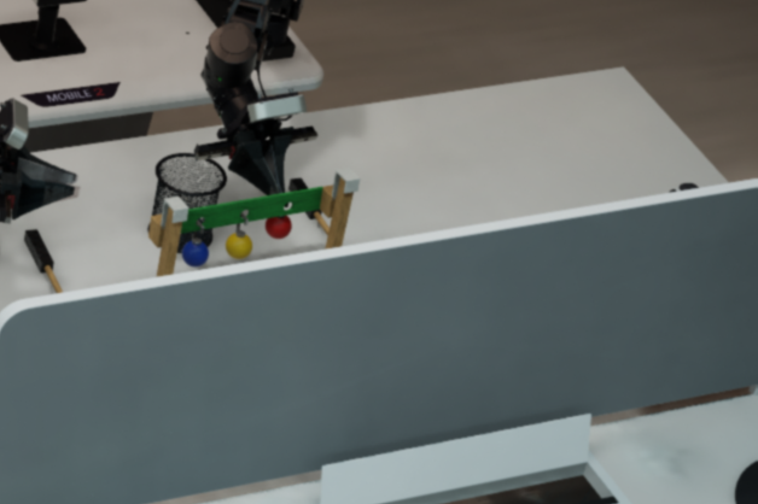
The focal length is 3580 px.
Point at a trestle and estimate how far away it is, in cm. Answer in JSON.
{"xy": [343, 204], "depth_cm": 445.9}
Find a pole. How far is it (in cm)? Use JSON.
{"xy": [36, 239], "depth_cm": 453.2}
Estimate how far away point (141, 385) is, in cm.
403.3
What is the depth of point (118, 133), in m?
5.054
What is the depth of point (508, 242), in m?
4.164
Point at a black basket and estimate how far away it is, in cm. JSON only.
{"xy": [213, 192], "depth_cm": 453.3}
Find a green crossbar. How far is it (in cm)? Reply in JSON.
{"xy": [272, 207], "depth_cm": 446.2}
